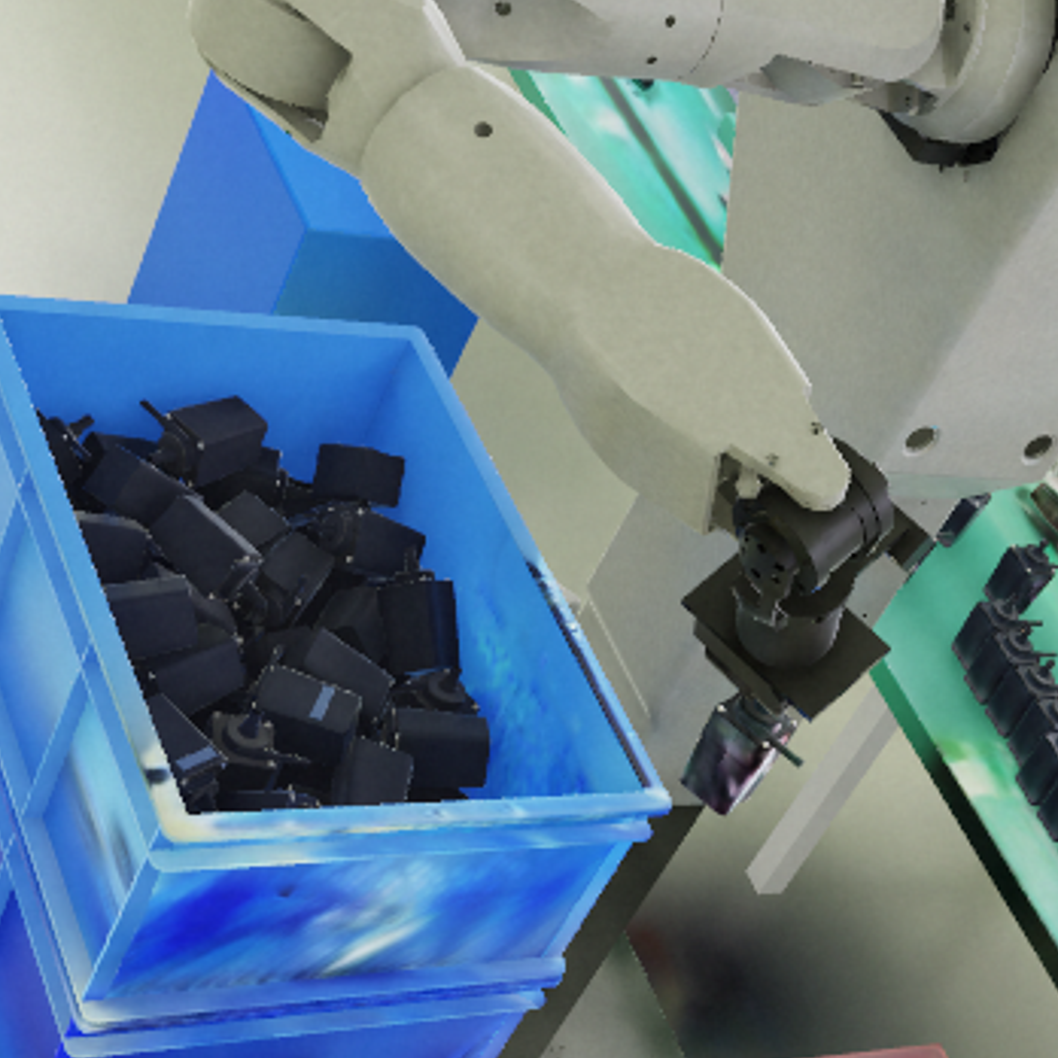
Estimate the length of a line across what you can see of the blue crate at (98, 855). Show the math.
Physical size ≈ 49.3 cm
Opposite edges: (180, 307), (403, 990)
Apparent size = sqrt((403 - 180)^2 + (990 - 307)^2) = 718 px
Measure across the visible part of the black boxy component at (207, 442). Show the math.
Physical size ≈ 7.6 cm
Opposite edges: (158, 444), (264, 440)
Apparent size = sqrt((264 - 158)^2 + (444 - 440)^2) = 106 px
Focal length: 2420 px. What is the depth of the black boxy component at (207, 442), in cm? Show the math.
Depth = focal length * physical size / apparent size = 2420 * 7.6 / 106 = 173.5 cm
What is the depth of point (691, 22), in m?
1.521
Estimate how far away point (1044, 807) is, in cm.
228.6
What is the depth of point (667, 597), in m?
2.031
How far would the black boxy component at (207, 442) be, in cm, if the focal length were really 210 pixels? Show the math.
Depth = focal length * physical size / apparent size = 210 * 7.6 / 106 = 15.1 cm
